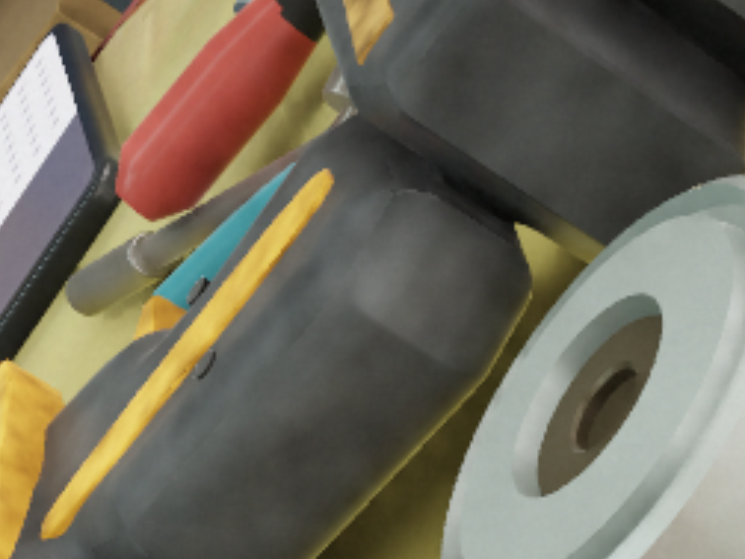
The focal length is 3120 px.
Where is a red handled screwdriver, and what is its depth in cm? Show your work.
Location: (279, 16)
Endpoints: (186, 65), (261, 127)
Apparent span = √((261 − 186)² + (127 − 65)²) = 97 px
Actual span ≈ 2.2 cm
Distance from the camera = focal length × actual span / apparent span = 3120 × 2.2 / 97 = 70.8 cm
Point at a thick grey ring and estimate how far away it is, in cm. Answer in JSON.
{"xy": [722, 554], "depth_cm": 39.6}
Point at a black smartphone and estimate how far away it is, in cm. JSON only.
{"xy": [1, 291], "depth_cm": 84.4}
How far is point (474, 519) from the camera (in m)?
0.438
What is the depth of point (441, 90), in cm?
46.5
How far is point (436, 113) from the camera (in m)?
0.468
